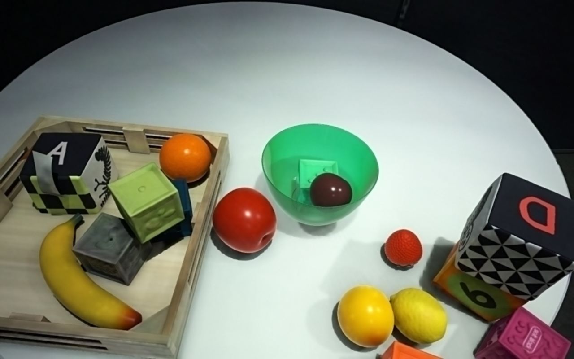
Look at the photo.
<question>In this image, is the green bowl near x=284, y=150 over 700 mm away from the camera? Answer yes or no.</question>
<answer>No</answer>
<question>Estimate the camera's range to the gray block near x=119, y=246.</question>
<answer>391 mm</answer>
<question>What depth would a depth sensor at the camera report for the yellow toy banana near x=95, y=300?</question>
<answer>366 mm</answer>
